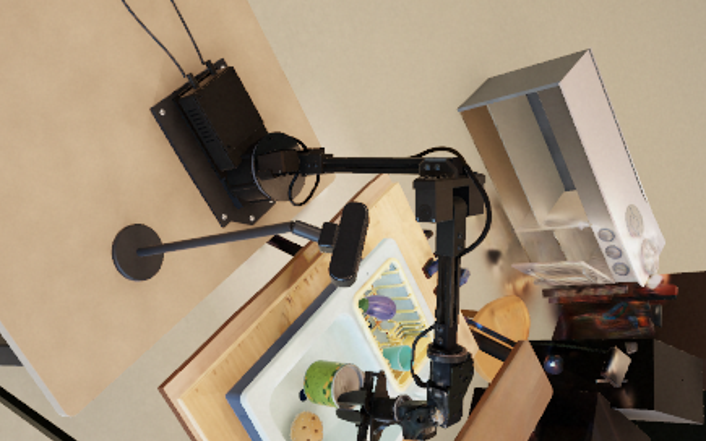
The purple eggplant at x=378, y=308 has a depth from the camera of 121.0 cm.
The image puts the orange-brown cookie at x=304, y=430 at a depth of 108.9 cm.
Seen from the camera, the open rectangular box at x=559, y=98 lies at a depth of 269.8 cm.
The point at x=469, y=378 has a depth from the camera of 94.9 cm.
